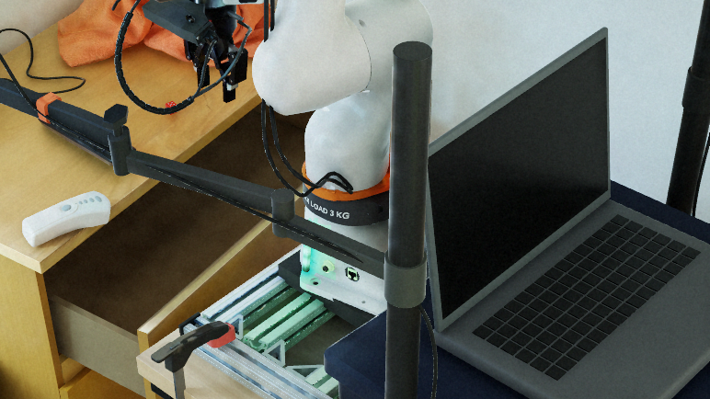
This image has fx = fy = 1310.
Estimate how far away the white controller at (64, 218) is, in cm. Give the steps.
True size ≈ 13.9 cm
Edges: (22, 232), (110, 203)
Size in the image = sqrt((110 - 22)^2 + (232 - 203)^2) = 93 px
Depth = focal length * true size / size in the image = 1310 * 13.9 / 93 = 195.8 cm
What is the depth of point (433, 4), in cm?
234.0
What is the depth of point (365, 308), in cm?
176.7
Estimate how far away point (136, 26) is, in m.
2.37
